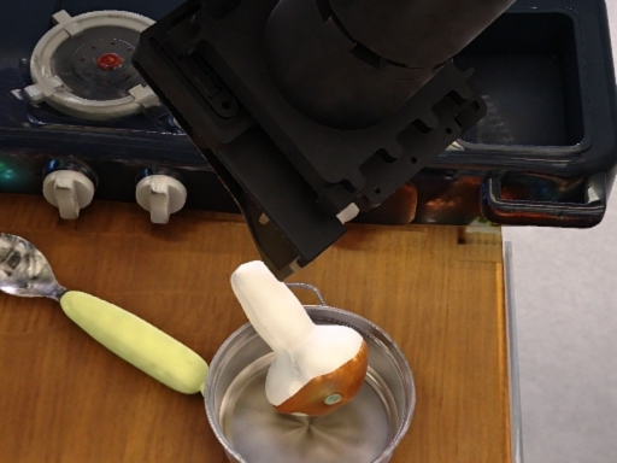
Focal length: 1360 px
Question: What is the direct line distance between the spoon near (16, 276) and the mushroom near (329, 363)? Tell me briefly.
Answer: Estimated: 18.7 centimetres.

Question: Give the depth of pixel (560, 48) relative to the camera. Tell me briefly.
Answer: 80.4 centimetres from the camera.

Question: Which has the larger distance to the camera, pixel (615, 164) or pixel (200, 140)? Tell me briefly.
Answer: Looks like pixel (615, 164).

